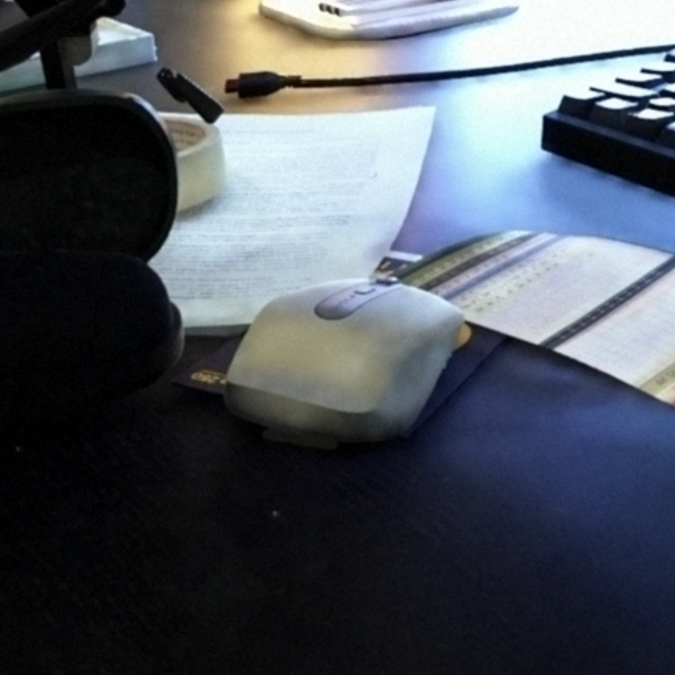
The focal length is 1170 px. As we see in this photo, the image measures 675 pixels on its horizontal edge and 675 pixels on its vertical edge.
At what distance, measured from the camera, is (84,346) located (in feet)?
1.209

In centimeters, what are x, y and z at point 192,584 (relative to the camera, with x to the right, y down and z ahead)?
(-3.8, 6.6, 31.5)

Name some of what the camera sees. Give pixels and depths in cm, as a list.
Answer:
- white mouse (316, 355): 36.4 cm
- striped card (621, 303): 43.4 cm
- black cable (266, 83): 74.1 cm

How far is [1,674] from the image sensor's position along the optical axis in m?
0.290

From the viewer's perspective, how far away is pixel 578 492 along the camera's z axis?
0.340 meters

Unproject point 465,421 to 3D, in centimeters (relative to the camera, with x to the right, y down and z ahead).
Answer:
(4.2, 2.8, 38.0)

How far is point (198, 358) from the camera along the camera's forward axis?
433 millimetres

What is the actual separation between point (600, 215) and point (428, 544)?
260 millimetres

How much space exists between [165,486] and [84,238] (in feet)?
0.422

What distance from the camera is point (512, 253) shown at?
1.607 feet

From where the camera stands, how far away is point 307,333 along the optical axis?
1.215 feet

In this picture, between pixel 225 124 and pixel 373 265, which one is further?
pixel 225 124

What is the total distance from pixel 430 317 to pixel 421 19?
55.5cm

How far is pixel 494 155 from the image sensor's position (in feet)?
2.038

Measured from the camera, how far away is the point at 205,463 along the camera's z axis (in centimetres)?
36.9

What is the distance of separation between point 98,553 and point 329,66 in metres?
0.546
